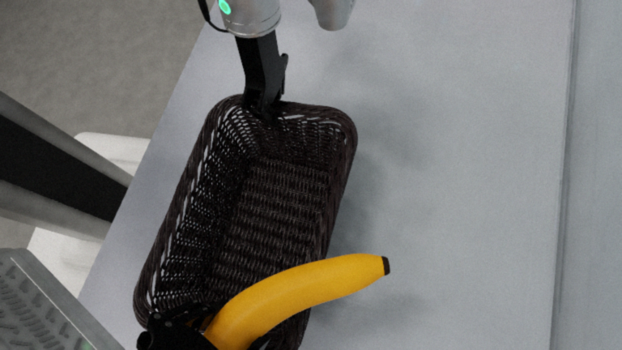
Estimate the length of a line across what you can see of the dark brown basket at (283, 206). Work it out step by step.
Real size: about 19.4 cm
Opposite edges: (174, 191), (326, 255)
Size in the image = sqrt((326 - 174)^2 + (255 - 191)^2) = 165 px
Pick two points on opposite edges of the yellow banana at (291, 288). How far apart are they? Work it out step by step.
Real size: about 3.7 cm
Opposite edges: (282, 271), (302, 310)
Size in the image = sqrt((302 - 282)^2 + (310 - 271)^2) = 44 px
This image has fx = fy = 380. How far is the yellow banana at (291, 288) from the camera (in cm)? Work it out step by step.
Depth = focal length * real size / size in the image = 380 * 3.7 / 44 = 32.0 cm
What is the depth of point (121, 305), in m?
0.510
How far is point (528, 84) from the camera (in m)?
0.559
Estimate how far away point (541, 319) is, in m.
0.449
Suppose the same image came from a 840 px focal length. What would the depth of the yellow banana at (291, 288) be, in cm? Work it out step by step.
Depth = focal length * real size / size in the image = 840 * 3.7 / 44 = 70.6 cm
